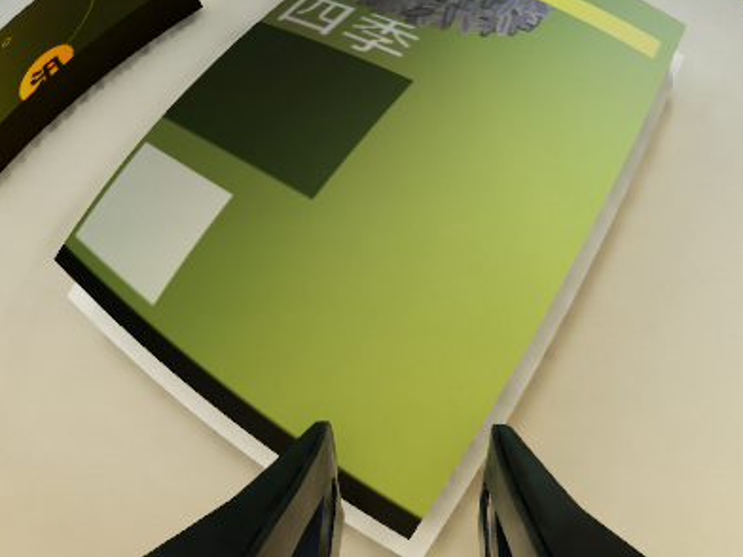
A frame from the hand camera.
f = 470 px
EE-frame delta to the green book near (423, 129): 0.3 cm to the right, 5.2 cm up, 10.0 cm forward
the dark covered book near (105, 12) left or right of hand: left
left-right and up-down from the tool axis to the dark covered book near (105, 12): 21.7 cm to the left, 14.6 cm up
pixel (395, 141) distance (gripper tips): 10.8 cm
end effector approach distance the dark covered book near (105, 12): 22.4 cm
